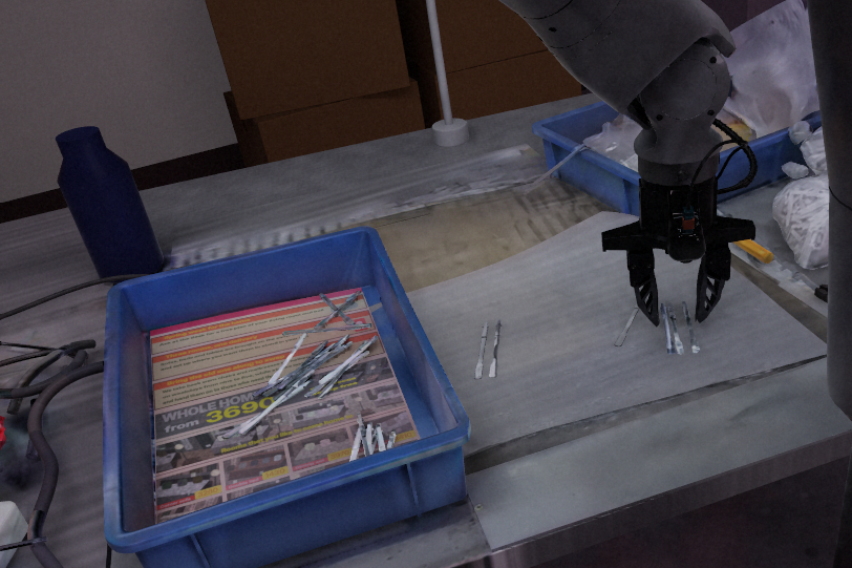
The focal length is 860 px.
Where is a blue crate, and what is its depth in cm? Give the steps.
Location: (311, 525)
Edge pixels: (103, 450), (438, 361)
Span in the image = sqrt((438 - 103)^2 + (450 - 361)^2) = 347 px
Physical span: about 28.7 cm
Distance from the camera = focal length * physical span / span in the image = 860 * 28.7 / 347 = 71.1 cm
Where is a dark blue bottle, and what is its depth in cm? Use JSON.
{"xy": [98, 198], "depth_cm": 105.0}
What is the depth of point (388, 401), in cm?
85.0
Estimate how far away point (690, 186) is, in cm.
73.9
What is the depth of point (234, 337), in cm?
95.9
